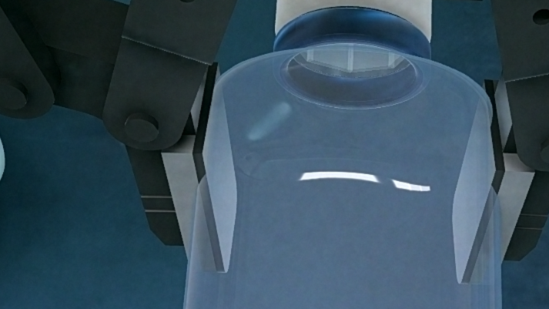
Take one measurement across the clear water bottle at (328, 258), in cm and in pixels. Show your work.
Actual size ≈ 5.1 cm
Opposite edges: (187, 258), (501, 258)
Apparent size = 501 − 187 = 314 px
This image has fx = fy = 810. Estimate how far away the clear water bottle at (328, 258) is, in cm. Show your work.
Depth = focal length × actual size ÷ apparent size = 810 × 5.1 ÷ 314 = 13.2 cm
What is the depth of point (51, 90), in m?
0.118
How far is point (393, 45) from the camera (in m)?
0.151
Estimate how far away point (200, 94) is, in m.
0.136
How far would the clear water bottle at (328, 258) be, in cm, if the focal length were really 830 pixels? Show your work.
Depth = focal length × actual size ÷ apparent size = 830 × 5.1 ÷ 314 = 13.5 cm
